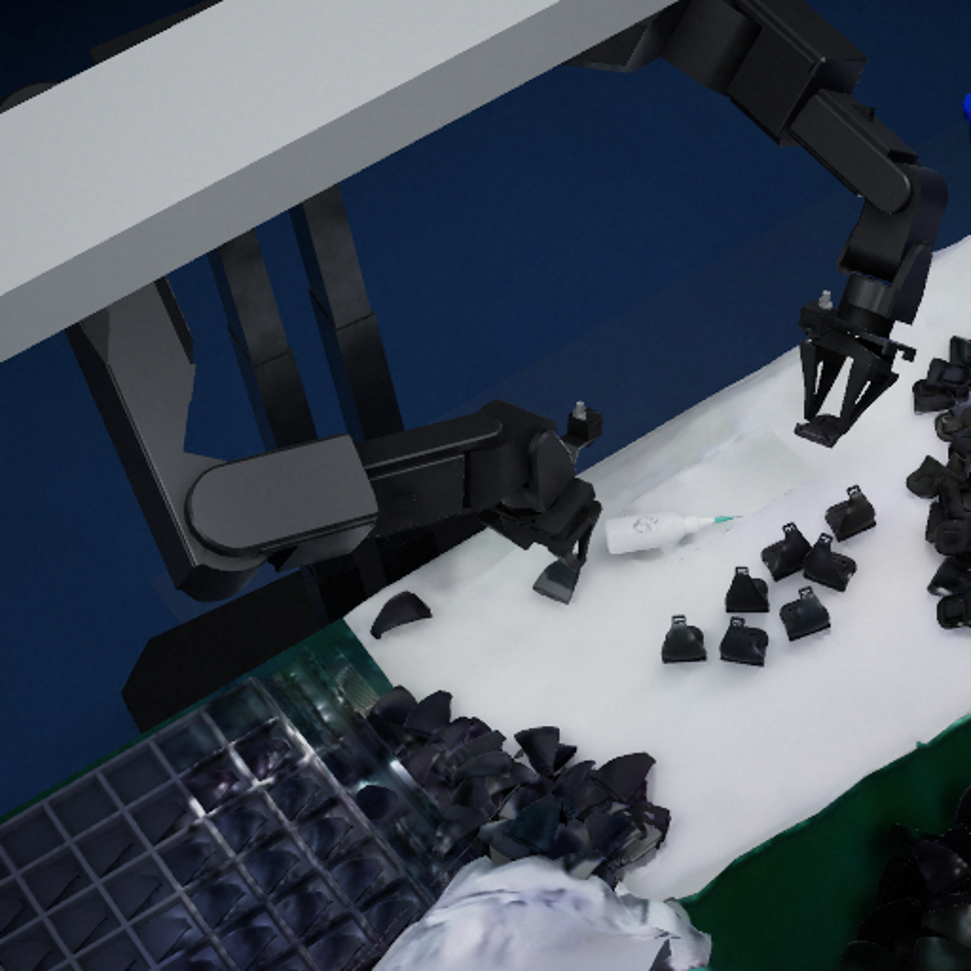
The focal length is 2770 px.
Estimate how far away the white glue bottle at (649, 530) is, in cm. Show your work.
True size ≈ 7.7 cm
Endpoints: (606, 537), (684, 525)
Size in pixels = √((684 - 606)² + (537 - 525)²) = 79 px
Depth = focal length · true size / size in pixels = 2770 · 7.7 / 79 = 270.0 cm
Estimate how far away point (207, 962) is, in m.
2.483
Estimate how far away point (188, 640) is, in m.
3.528
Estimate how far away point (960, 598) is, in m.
2.640
